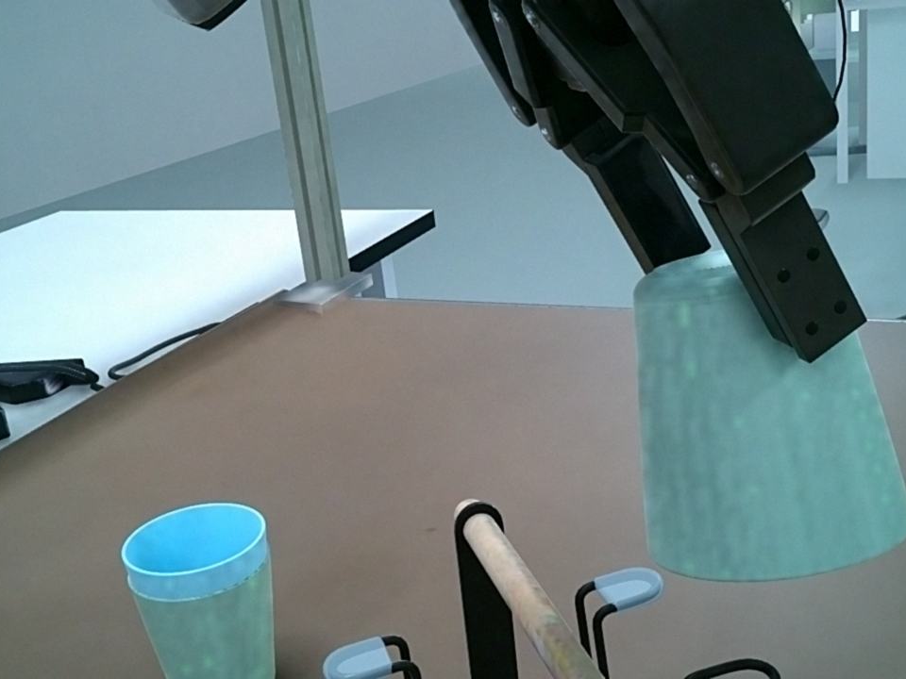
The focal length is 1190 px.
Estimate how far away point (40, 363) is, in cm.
122.5
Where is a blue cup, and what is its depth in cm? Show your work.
Pixel: (230, 539)
Edge pixels: (126, 568), (266, 534)
Size in the image = sqrt((266 - 126)^2 + (568 - 534)^2) = 144 px
Physical size ≈ 7.4 cm
Depth = focal length * physical size / size in the image = 1190 * 7.4 / 144 = 61.2 cm
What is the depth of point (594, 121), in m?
0.363
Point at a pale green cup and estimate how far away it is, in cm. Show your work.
Pixel: (739, 438)
Edge pixels: (639, 423), (881, 405)
Size in the image = sqrt((881 - 639)^2 + (423 - 405)^2) = 243 px
Physical size ≈ 6.7 cm
Depth = focal length * physical size / size in the image = 1190 * 6.7 / 243 = 32.8 cm
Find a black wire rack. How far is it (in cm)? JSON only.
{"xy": [490, 622], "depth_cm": 47.7}
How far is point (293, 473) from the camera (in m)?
0.939
